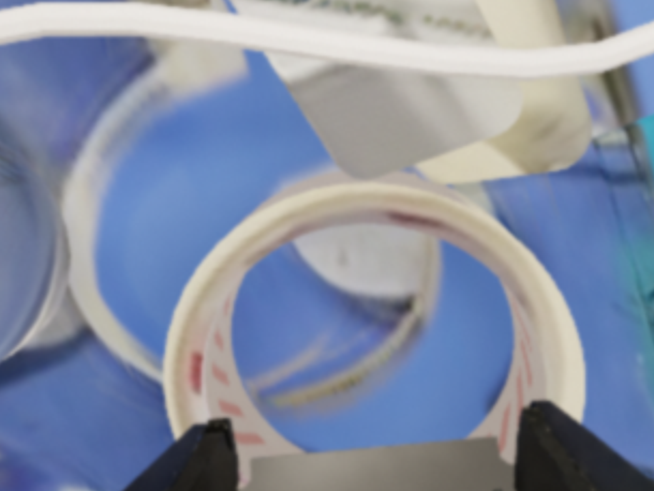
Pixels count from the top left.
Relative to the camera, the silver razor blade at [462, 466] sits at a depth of 95 mm.
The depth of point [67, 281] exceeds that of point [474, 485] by 78 mm.
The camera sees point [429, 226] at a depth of 135 mm.
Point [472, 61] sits 91 mm from the camera.
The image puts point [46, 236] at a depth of 159 mm.
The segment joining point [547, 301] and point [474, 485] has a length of 53 mm.
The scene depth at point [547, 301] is 136 mm.
